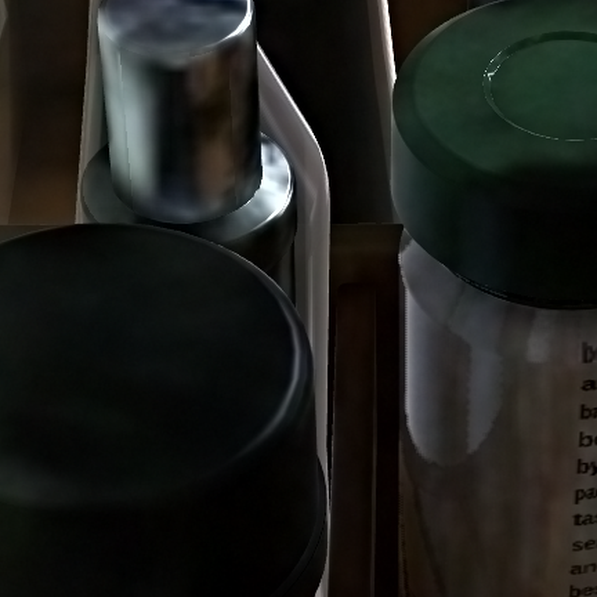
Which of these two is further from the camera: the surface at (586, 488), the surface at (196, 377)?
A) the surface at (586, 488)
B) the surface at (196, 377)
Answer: A
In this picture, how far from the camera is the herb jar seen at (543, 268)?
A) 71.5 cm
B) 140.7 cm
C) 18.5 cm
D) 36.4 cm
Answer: D
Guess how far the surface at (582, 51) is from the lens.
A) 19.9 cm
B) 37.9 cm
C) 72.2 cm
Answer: B
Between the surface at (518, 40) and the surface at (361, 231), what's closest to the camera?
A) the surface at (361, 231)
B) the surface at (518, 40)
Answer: B
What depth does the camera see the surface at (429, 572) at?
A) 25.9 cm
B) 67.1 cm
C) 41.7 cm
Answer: C
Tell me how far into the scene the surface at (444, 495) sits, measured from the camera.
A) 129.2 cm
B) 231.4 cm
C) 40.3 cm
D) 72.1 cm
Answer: C
